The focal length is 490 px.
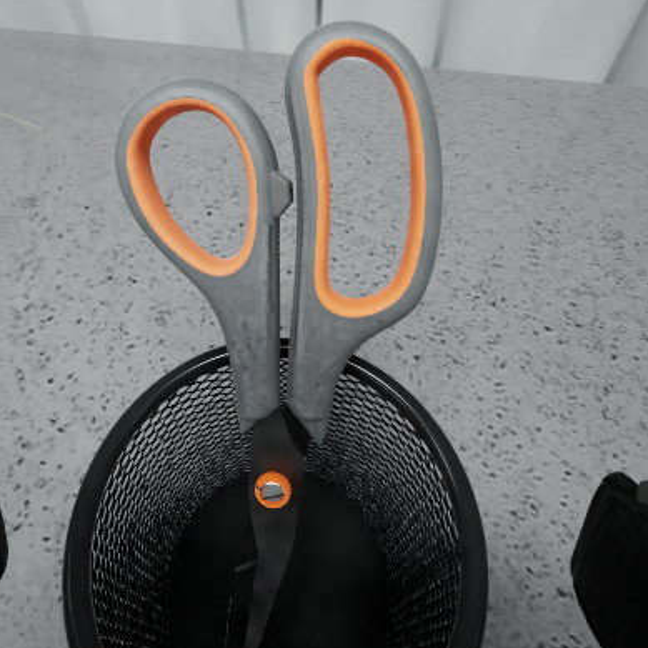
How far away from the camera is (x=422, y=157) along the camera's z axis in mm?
107

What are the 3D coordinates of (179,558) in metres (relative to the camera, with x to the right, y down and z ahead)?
(-0.055, 0.085, 0.194)

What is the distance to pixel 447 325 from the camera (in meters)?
0.266

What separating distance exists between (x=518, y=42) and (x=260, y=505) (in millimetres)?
468

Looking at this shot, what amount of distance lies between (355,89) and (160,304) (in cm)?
26.2

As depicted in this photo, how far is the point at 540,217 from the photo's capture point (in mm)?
318

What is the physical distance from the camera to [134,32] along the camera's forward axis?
467mm

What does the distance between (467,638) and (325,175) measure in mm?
96

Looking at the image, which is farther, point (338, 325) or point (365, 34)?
point (338, 325)

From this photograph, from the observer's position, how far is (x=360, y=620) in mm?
190

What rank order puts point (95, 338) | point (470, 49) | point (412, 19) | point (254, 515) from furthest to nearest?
point (470, 49) > point (412, 19) > point (95, 338) > point (254, 515)

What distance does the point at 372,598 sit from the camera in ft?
0.635

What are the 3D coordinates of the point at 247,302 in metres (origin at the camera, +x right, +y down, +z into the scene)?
(-0.019, -0.006, 0.120)

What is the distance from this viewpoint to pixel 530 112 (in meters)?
0.388

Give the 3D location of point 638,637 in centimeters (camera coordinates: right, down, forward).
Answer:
(4.5, 4.4, 8.3)

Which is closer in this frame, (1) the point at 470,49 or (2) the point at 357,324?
(2) the point at 357,324

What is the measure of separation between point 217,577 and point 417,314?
153 mm

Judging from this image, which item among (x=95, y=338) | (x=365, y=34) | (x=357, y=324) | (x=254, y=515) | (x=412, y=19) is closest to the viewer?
(x=365, y=34)

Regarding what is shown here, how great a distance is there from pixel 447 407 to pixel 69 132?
32.7 centimetres

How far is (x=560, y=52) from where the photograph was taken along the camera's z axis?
0.438m

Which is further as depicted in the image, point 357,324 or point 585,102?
point 585,102

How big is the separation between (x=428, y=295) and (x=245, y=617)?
0.171 metres

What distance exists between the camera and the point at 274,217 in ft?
0.373
